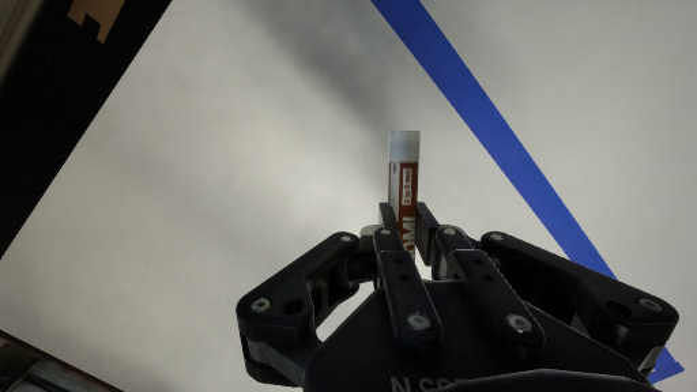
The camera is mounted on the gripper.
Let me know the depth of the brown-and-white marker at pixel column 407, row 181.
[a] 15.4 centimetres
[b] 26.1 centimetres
[a]

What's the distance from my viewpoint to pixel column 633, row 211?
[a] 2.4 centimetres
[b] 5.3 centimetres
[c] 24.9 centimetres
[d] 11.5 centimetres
[c]

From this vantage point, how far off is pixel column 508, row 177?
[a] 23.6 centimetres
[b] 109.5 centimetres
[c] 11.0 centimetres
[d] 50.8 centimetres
[a]

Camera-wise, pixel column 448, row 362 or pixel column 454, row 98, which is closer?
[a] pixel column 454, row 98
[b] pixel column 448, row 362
[b]

